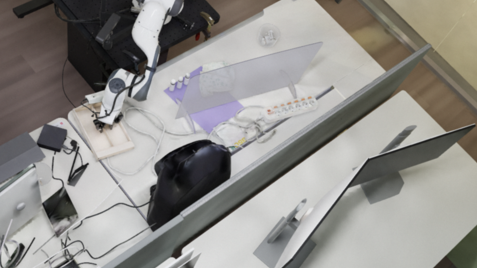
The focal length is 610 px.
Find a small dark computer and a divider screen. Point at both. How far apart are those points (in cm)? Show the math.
Small dark computer: at (52, 137), depth: about 273.7 cm
Divider screen: at (249, 81), depth: about 296.0 cm
Gap in the image plane: about 92.5 cm
Depth gap = 296.0 - 273.7 = 22.3 cm
Distance = sqrt(gap in the image plane^2 + depth gap^2) = sqrt(92.5^2 + 22.3^2) = 95.2 cm
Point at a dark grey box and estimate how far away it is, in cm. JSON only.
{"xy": [22, 153], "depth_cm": 264.7}
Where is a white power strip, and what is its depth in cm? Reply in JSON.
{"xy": [309, 102], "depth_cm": 317.5}
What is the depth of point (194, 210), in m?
2.33
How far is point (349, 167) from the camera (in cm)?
305.6
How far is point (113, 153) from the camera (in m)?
2.77
